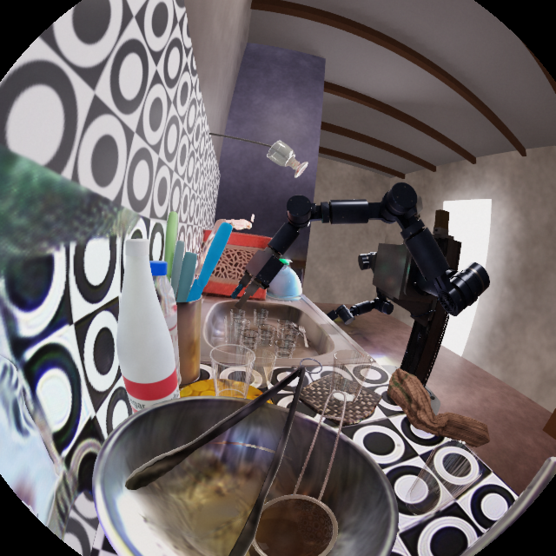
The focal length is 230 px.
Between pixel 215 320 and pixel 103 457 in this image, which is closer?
pixel 103 457

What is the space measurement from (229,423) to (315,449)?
0.10 meters

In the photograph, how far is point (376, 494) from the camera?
130 millimetres

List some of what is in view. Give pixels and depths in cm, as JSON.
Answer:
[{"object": "small strainer", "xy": [309, 524], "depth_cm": 13.6}, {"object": "white bottle", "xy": [145, 367], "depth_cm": 20.9}, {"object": "clear cup", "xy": [230, 357], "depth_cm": 36.9}, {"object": "teal utensil", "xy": [184, 291], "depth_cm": 40.7}]

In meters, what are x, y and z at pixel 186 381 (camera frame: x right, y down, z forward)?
(-0.167, 0.189, 0.376)

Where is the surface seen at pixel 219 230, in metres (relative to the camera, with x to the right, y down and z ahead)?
(-0.103, -0.083, 0.398)

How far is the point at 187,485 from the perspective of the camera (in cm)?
17.0

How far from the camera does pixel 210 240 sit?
2.515 ft

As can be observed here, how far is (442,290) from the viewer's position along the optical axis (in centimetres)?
53.3

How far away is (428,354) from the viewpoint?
0.94 metres

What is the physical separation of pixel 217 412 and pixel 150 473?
0.373ft

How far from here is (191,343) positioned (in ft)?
1.22

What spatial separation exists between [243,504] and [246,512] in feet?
0.04

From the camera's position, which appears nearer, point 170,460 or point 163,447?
point 170,460

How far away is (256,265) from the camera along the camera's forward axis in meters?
0.66

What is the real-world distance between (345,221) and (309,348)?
0.43 meters

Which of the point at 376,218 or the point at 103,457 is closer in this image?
the point at 103,457

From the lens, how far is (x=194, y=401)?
227mm
